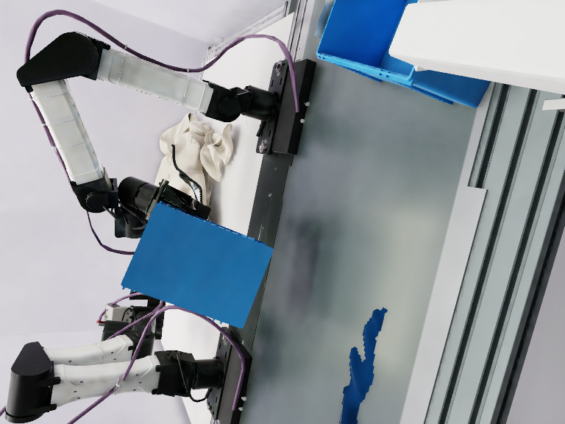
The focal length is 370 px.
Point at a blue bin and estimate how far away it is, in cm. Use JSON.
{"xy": [188, 252], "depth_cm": 55.7}
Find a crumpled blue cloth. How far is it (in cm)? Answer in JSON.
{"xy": [360, 389], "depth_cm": 49.6}
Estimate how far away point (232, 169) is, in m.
1.033
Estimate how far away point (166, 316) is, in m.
1.448
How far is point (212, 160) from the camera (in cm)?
113.5
